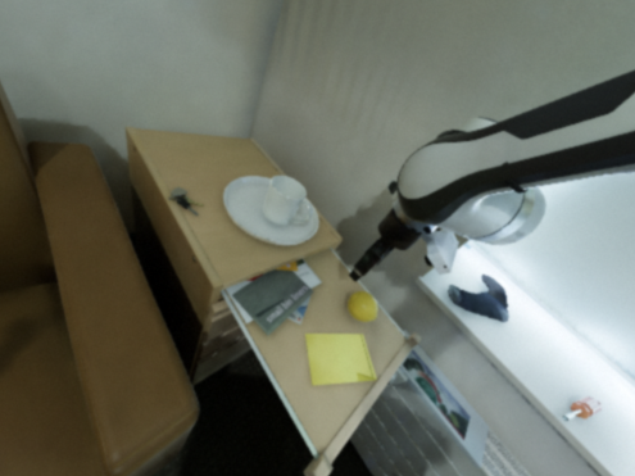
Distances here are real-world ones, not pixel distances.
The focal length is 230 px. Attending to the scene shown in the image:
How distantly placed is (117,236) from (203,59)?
0.67 metres

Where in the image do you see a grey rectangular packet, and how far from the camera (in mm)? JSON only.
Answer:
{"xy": [279, 303], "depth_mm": 485}

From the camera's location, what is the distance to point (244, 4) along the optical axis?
0.72m

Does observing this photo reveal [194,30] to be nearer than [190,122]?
Yes

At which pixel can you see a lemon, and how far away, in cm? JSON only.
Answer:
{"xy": [367, 311], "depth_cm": 51.6}

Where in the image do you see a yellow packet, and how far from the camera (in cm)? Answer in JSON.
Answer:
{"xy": [341, 356], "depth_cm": 47.3}

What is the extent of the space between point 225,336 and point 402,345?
0.46 m

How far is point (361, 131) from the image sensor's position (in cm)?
68.5

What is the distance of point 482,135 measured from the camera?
0.695ft

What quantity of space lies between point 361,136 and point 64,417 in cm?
92.0

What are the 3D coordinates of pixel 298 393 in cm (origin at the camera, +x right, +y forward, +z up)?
(-3.3, 39.4, -26.6)

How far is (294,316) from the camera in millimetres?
487

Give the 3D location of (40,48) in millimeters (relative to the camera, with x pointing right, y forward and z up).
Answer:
(-666, 542, 457)

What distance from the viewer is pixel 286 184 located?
1.965 ft

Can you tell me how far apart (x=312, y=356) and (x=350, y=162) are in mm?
563

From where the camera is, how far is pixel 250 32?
30.77 inches

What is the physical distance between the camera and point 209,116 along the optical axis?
0.90 metres

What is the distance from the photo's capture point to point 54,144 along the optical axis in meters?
0.52

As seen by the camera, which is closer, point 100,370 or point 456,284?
point 100,370

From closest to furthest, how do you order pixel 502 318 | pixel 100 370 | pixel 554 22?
1. pixel 100 370
2. pixel 554 22
3. pixel 502 318

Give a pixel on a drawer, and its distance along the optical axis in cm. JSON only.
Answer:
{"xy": [327, 430], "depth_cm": 37.6}
